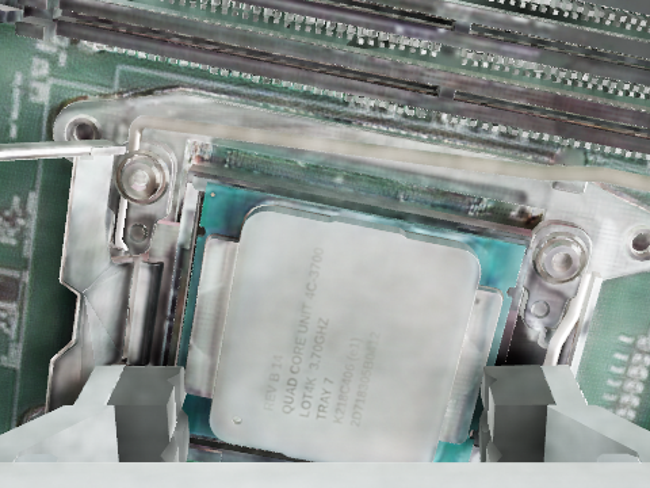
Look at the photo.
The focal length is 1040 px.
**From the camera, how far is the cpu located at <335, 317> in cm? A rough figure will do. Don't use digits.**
Seventeen centimetres

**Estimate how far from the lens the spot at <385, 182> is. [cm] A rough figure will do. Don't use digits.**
Seventeen centimetres

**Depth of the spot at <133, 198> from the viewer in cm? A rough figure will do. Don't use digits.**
Seventeen centimetres

